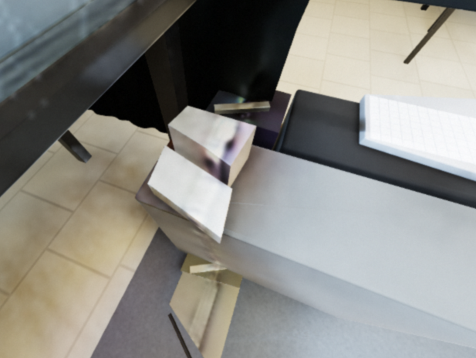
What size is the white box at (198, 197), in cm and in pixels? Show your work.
Actual size ≈ 14.0 cm
Endpoints: (154, 168), (226, 216)
Size in the image = √((226 − 154)² + (216 − 168)²) = 87 px
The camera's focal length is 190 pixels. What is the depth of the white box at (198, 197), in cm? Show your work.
Distance from the camera = focal length × actual size / size in the image = 190 × 14.0 / 87 = 30.6 cm
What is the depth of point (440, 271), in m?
0.28
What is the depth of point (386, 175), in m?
0.36
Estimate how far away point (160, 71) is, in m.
0.36
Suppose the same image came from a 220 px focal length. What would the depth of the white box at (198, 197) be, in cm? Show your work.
Distance from the camera = focal length × actual size / size in the image = 220 × 14.0 / 87 = 35.4 cm
